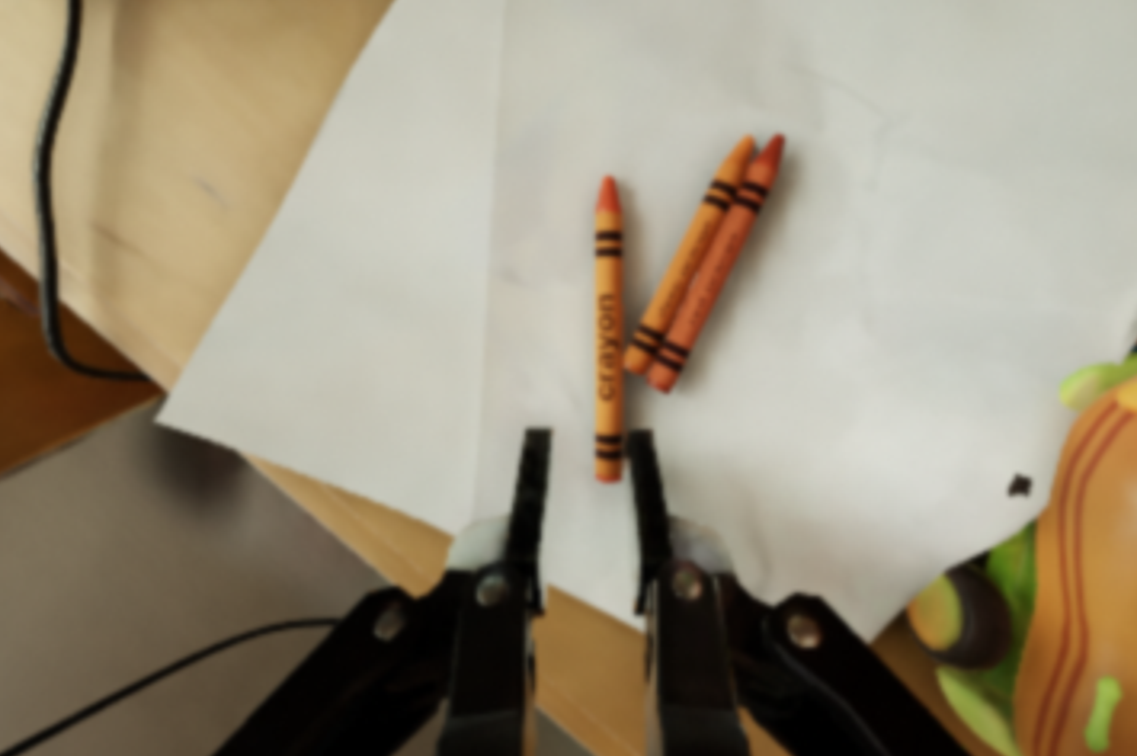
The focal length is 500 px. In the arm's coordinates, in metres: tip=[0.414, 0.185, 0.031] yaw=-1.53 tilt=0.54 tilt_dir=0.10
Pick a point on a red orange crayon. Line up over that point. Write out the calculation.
Red orange crayon: pixel (709, 283)
Where the gripper would land: (589, 433)
Gap right in the image ≈ 0.035 m
Gap up in the image ≈ 0.046 m
Image right, in the arm's axes = (cos(yaw), sin(yaw)) = (cos(-1.53), sin(-1.53)) = (0.041, -0.999)
Image up, in the arm's axes = (-sin(yaw), cos(yaw)) = (0.999, 0.041)
Move = gap right × image right + gap up × image up = 0.035 × (0.041, -0.999) + 0.046 × (0.999, 0.041) = (0.047, -0.033) m
Goal = tip + move = (0.414, 0.185) + (0.047, -0.033) = (0.461, 0.152) m
Distance to move = √(0.047² + (-0.033)²) = 0.057 m
Lined up before the move (within 0.02 m)? 0.057 ≥ 0.02, so no
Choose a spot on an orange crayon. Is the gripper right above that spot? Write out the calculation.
Orange crayon: pixel (613, 344)
Where the gripper would land: (589, 433)
Gap right in the image ≈ 0.007 m
Gap up in the image ≈ 0.029 m
Image right, in the arm's axes = (cos(yaw), sin(yaw)) = (cos(-1.53), sin(-1.53)) = (0.041, -0.999)
Image up, in the arm's axes = (-sin(yaw), cos(yaw)) = (0.999, 0.041)
Move = gap right × image right + gap up × image up = 0.007 × (0.041, -0.999) + 0.029 × (0.999, 0.041) = (0.029, -0.006) m
Goal = tip + move = (0.414, 0.185) + (0.029, -0.006) = (0.443, 0.179) m
Distance to move = √(0.029² + (-0.006)²) = 0.030 m
Lined up (within 0.02 m)? 0.030 ≥ 0.02, so no
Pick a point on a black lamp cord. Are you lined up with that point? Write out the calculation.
Black lamp cord: pixel (46, 139)
Where the gripper would land: (589, 433)
Gap right in the image ≈ -0.157 m
Gap up in the image ≈ 0.088 m
Image right, in the arm's axes = (cos(yaw), sin(yaw)) = (cos(-1.53), sin(-1.53)) = (0.041, -0.999)
Image up, in the arm's axes = (-sin(yaw), cos(yaw)) = (0.999, 0.041)
Move = gap right × image right + gap up × image up = -0.157 × (0.041, -0.999) + 0.088 × (0.999, 0.041) = (0.081, 0.160) m
Goal = tip + move = (0.414, 0.185) + (0.081, 0.160) = (0.495, 0.345) m
Distance to move = √(0.081² + 0.160²) = 0.179 m
Lined up (within 0.02 m)? 0.179 ≥ 0.02, so no
